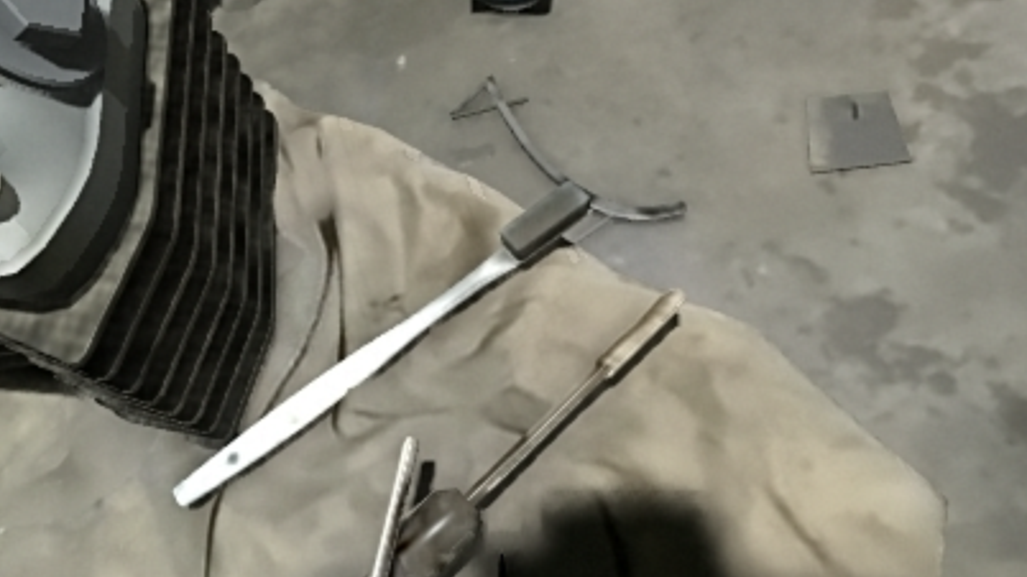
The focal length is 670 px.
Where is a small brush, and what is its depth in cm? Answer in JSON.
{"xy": [542, 231], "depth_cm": 21.2}
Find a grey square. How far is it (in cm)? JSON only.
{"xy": [834, 134], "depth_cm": 57.9}
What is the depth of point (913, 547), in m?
0.177
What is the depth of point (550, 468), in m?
0.197
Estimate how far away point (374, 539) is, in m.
0.200
